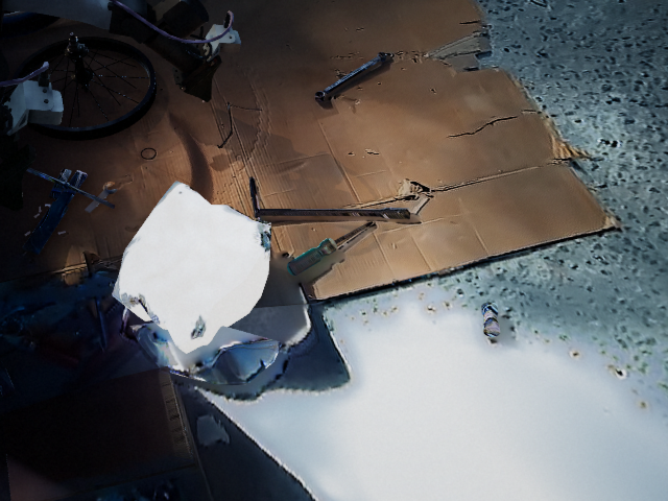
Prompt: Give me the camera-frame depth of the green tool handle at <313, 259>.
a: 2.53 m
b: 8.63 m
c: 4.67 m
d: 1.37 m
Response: d: 1.37 m

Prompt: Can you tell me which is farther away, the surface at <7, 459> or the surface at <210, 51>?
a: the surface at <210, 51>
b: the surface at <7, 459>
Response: a: the surface at <210, 51>

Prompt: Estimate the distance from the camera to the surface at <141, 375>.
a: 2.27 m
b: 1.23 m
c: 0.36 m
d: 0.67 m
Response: b: 1.23 m

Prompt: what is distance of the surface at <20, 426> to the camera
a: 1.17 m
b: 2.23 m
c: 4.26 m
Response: a: 1.17 m

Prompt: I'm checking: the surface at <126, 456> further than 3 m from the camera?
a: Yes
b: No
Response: b: No

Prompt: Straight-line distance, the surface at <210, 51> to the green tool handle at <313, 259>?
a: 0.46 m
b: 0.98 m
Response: a: 0.46 m

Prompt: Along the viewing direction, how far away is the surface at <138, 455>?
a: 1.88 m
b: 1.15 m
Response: b: 1.15 m

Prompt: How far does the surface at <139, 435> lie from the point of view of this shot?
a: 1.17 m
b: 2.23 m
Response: a: 1.17 m

